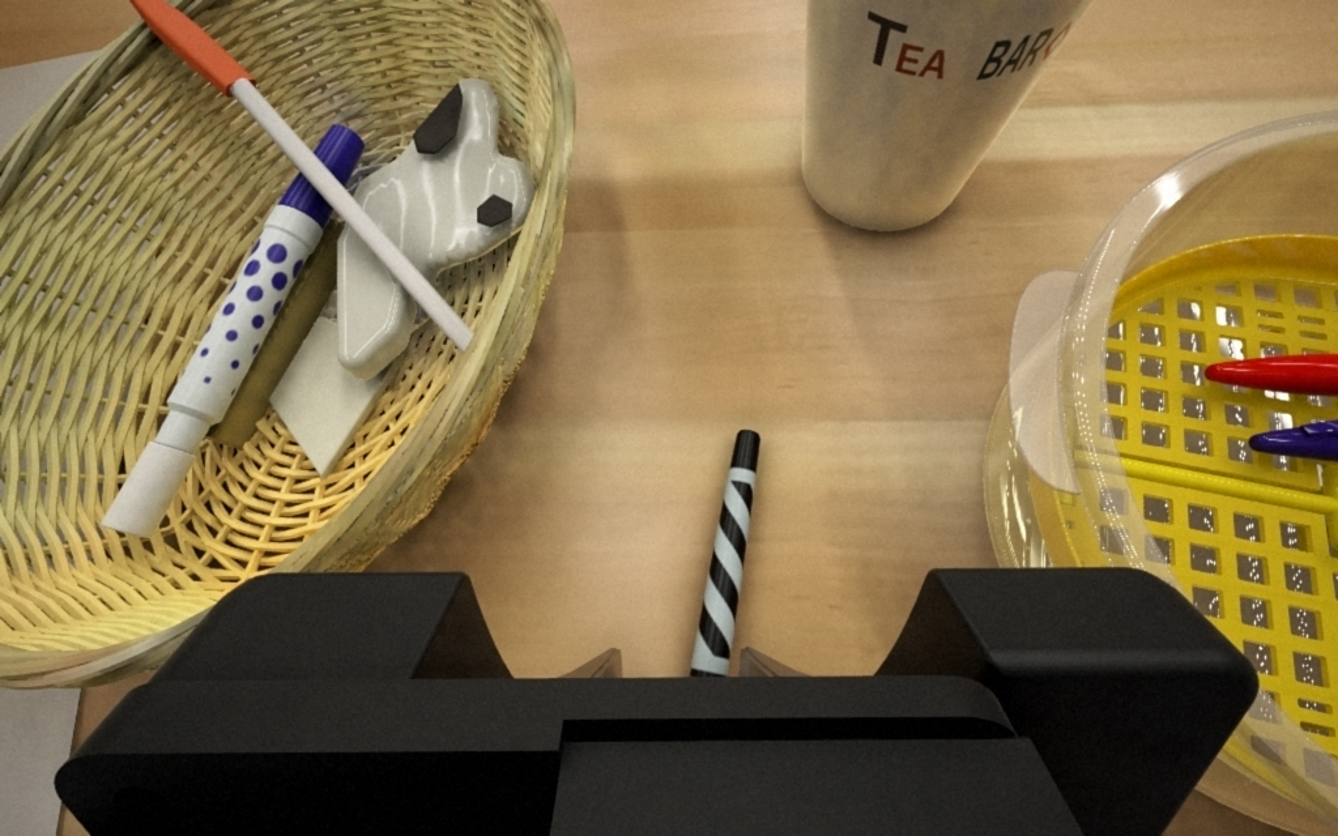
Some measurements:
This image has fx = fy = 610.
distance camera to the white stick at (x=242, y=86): 192 mm
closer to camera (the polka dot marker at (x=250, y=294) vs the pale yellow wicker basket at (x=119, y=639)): the pale yellow wicker basket
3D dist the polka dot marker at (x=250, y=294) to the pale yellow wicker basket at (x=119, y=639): 100 mm
